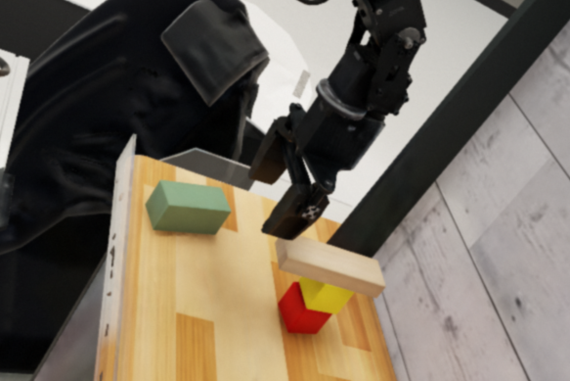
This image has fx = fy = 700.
- the green rectangular block at [206, 208] length: 0.070 m
- the green rectangular block at [206, 208]_width: 0.041 m
- camera range to the yellow block at [331, 304]: 0.552 m
